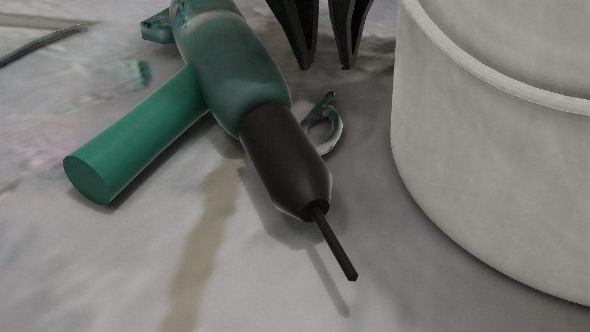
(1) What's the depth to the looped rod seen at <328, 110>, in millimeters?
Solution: Approximately 454 mm.
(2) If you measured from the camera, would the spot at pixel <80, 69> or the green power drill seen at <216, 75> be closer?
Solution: The green power drill seen at <216, 75>.
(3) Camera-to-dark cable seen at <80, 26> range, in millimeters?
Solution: Approximately 546 mm.
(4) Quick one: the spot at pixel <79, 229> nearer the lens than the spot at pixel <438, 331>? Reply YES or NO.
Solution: NO.
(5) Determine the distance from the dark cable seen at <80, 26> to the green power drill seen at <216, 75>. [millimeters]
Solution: Approximately 192 mm.
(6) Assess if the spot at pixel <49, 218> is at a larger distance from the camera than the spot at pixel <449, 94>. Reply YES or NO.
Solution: YES.
